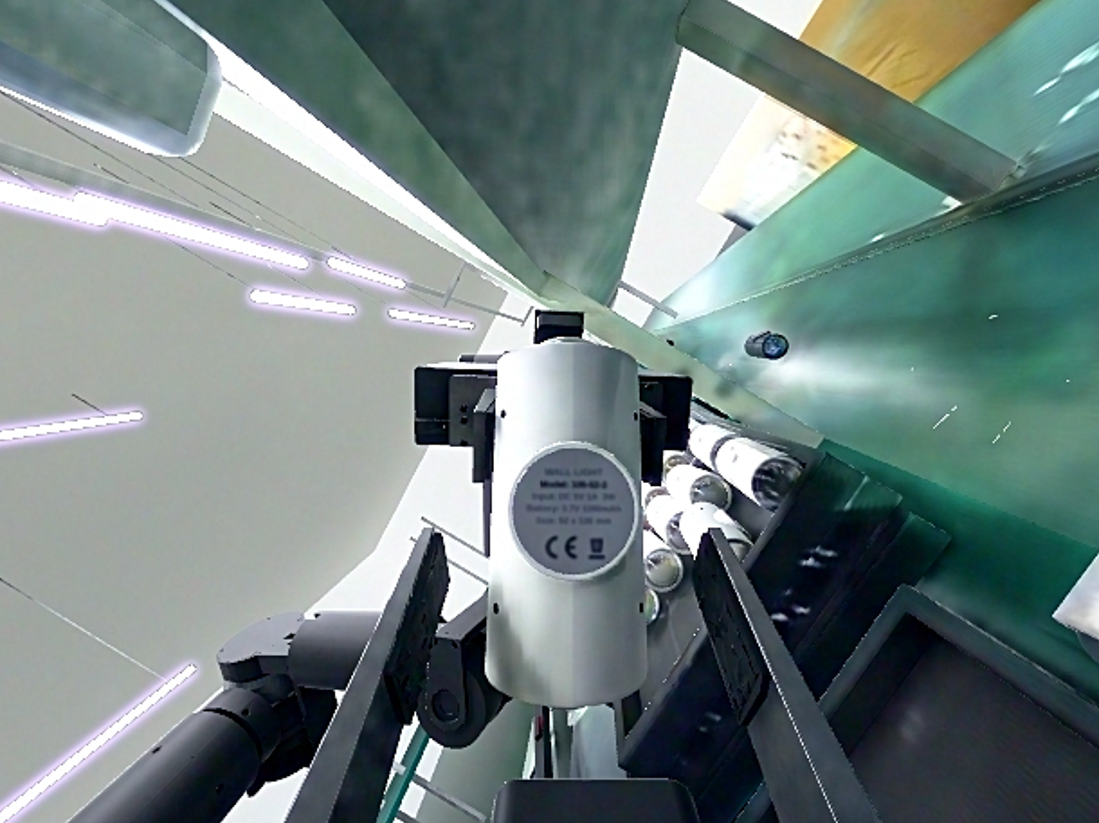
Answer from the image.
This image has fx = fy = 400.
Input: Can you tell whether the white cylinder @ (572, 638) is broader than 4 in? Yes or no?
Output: No
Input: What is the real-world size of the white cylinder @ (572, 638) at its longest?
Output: 4 in
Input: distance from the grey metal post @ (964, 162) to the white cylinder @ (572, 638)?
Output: 27 in
